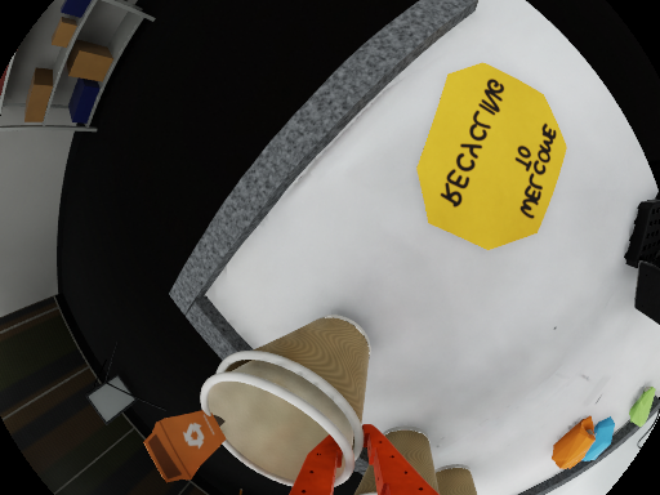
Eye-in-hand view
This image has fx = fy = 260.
The spot at (132, 159) — depth?
(A) 1.210 m
(B) 2.314 m
-> A
In this picture, how far from the camera is the beige paper cup at pixel (334, 362)?
(A) 0.114 m
(B) 0.063 m
-> A
How far is the yellow welcome sign at pixel (490, 126) from me, looking through this camera?
(A) 0.083 m
(B) 0.137 m
-> B
How far does the spot at (172, 267) lie from the point of view of this shot?
(A) 1.251 m
(B) 2.598 m
-> A
Work out how far the spot at (223, 310) is from the camera's viewpoint.
(A) 0.495 m
(B) 0.236 m
-> B
What's the camera depth reading for the spot at (601, 179)?
(A) 0.174 m
(B) 0.405 m
(C) 0.265 m
(D) 0.114 m
-> D
I need to know which is nearer the camera, the spot at (340, 25) or the spot at (204, 379).
(A) the spot at (204, 379)
(B) the spot at (340, 25)
-> B
What is the distance between the camera and the spot at (574, 169)?
(A) 0.043 m
(B) 0.122 m
(C) 0.072 m
(D) 0.206 m
-> B
